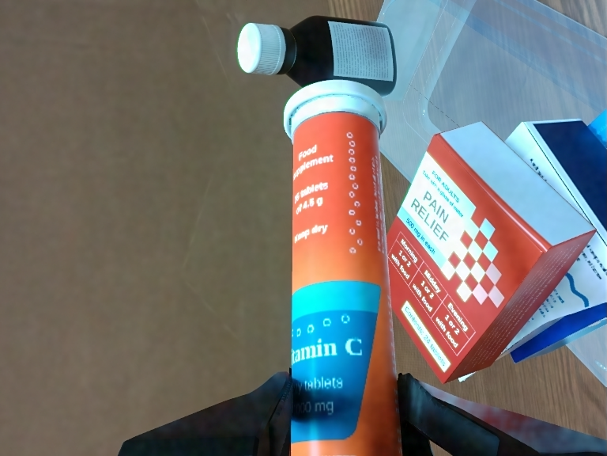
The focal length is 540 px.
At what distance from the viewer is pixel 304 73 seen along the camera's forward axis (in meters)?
0.351

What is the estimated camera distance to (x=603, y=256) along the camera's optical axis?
0.652ft

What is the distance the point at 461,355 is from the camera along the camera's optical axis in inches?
9.00

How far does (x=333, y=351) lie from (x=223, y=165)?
1.373 feet

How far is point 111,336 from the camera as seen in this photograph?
0.465m

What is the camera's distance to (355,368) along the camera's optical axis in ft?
0.437

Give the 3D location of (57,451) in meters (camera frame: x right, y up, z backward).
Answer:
(-0.198, -0.179, -0.436)

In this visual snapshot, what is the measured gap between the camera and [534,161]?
0.220 m

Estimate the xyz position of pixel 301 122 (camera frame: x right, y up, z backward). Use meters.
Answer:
(-0.001, 0.033, -0.171)

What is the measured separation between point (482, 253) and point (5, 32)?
0.429m

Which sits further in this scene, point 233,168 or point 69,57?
point 233,168

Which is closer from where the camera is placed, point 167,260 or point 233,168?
point 167,260

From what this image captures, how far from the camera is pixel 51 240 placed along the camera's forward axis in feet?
1.471

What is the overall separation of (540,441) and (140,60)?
0.495 m

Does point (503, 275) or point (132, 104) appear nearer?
point (503, 275)

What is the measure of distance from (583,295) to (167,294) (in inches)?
14.50

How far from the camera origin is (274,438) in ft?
0.301
